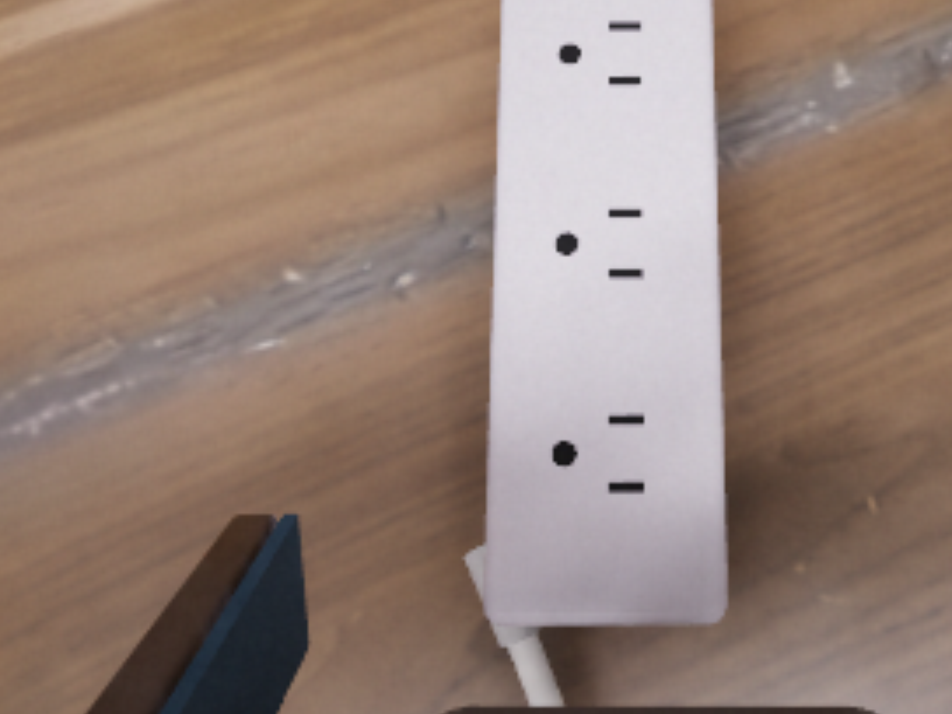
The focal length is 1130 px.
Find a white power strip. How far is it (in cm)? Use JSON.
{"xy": [649, 348], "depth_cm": 22.6}
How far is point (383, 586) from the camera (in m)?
0.257
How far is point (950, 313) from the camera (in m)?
0.275
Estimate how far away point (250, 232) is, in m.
0.281
